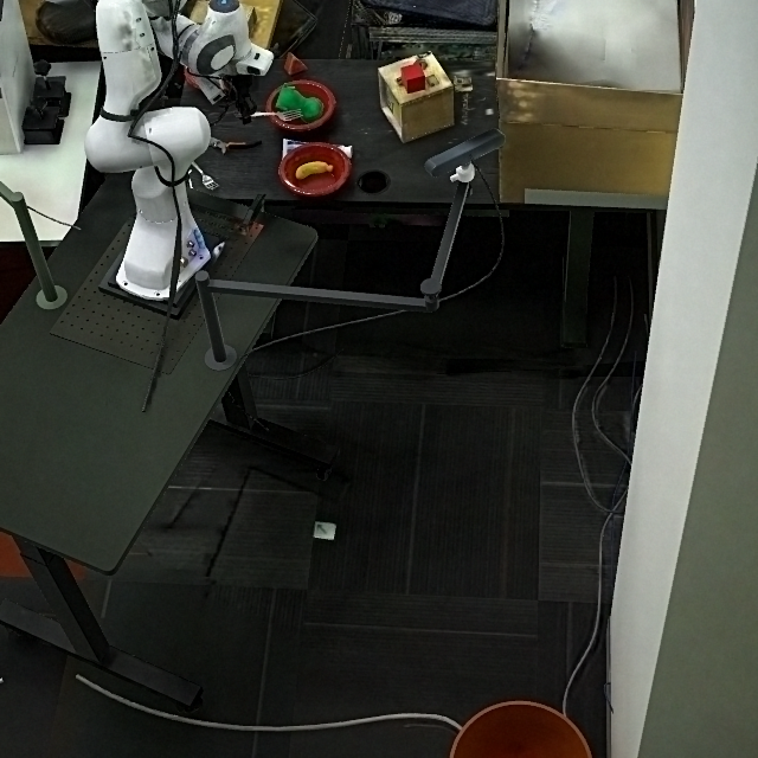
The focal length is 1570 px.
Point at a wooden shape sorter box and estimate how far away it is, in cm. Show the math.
Location: (435, 110)
Opposite edges: (403, 59), (430, 133)
Apparent size = sqrt((430 - 403)^2 + (133 - 59)^2) = 79 px
True size: about 19.5 cm
Distance = focal length * true size / apparent size = 1570 * 19.5 / 79 = 387.5 cm
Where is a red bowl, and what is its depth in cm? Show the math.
Location: (306, 155)
Opposite edges: (279, 169), (350, 169)
Apparent size = 350 - 279 = 71 px
True size: about 17.4 cm
Distance = focal length * true size / apparent size = 1570 * 17.4 / 71 = 384.8 cm
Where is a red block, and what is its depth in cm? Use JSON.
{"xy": [413, 81], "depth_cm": 383.2}
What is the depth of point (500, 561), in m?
4.071
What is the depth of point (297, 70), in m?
4.114
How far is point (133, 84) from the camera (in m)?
3.119
